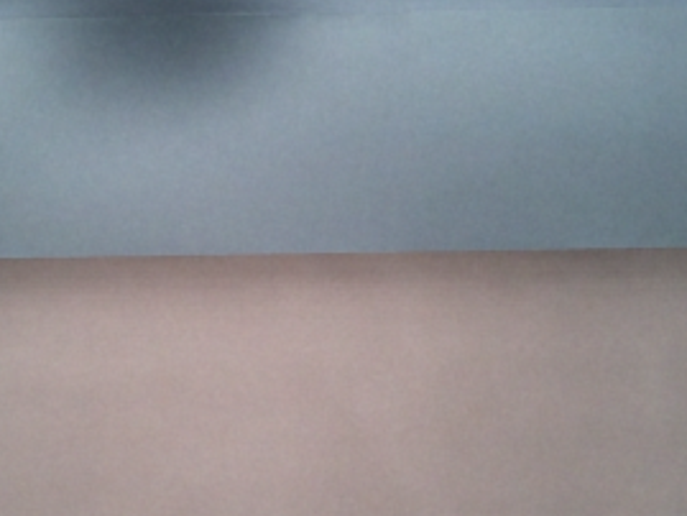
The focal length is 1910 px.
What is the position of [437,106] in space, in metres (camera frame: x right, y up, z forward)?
(0.003, 0.005, 0.066)

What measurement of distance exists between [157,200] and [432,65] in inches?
0.42

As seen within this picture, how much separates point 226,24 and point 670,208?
0.055 ft

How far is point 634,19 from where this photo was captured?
0.214 ft

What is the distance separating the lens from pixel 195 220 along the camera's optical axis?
0.219ft

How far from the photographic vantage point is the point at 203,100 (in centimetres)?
6.6

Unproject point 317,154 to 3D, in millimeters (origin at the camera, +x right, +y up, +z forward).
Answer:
(-1, 4, 66)

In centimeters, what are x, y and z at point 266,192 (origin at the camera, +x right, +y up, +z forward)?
(-0.3, 0.2, 6.7)

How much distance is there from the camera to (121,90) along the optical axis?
65 mm

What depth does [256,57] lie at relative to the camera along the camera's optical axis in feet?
0.21

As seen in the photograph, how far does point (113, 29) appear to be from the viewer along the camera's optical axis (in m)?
0.07

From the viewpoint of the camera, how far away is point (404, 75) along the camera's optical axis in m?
0.07

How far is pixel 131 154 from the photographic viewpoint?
66 mm

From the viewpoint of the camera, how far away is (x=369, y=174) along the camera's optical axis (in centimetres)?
6.7
